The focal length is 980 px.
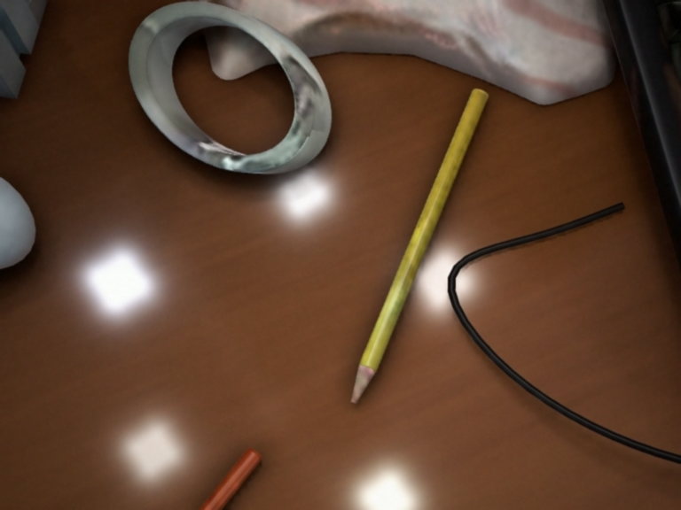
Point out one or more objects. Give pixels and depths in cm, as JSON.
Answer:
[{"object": "yellow stick", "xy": [457, 142], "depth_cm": 42.5}, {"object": "orange pen", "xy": [249, 461], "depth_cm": 38.1}]

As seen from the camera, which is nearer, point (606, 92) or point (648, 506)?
point (648, 506)

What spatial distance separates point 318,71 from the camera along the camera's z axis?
0.446 metres

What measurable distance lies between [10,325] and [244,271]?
100mm

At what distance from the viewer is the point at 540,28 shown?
0.431 meters

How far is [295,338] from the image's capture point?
1.327 feet

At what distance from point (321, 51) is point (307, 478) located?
0.191m

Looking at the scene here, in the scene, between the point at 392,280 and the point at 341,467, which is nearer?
the point at 341,467

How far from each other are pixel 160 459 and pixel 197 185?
119mm

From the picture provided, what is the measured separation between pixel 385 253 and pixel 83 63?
166 millimetres

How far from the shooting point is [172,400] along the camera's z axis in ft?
1.301

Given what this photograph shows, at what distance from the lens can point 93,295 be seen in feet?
1.352

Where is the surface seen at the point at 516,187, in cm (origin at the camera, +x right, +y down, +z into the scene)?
(7.6, -2.9, 42.5)

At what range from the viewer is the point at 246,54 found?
0.441 metres

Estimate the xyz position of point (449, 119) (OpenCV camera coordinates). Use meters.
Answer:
(0.048, -0.061, 0.437)

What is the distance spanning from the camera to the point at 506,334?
403 millimetres

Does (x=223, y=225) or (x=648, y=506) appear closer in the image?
(x=648, y=506)

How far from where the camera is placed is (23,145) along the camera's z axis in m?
0.436
